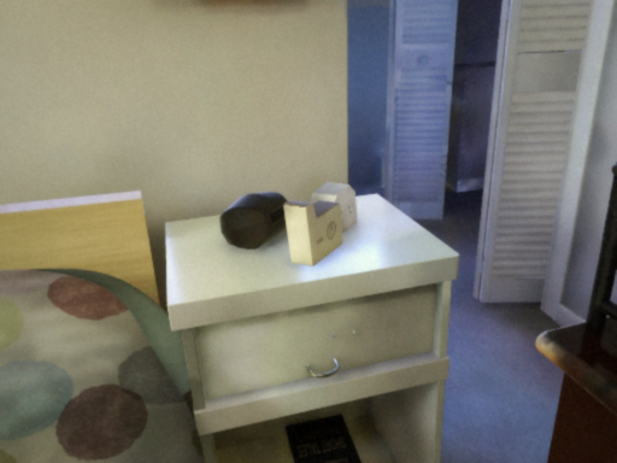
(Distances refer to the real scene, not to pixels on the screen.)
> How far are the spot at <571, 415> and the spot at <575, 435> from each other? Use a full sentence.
The straight-line distance between the spot at <571, 415> and the spot at <575, 435> is 1.9 cm.
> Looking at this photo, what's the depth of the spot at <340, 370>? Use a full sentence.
The image puts the spot at <340, 370> at a depth of 86.2 cm.
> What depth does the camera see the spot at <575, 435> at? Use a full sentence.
The spot at <575, 435> is at a depth of 46.8 cm.
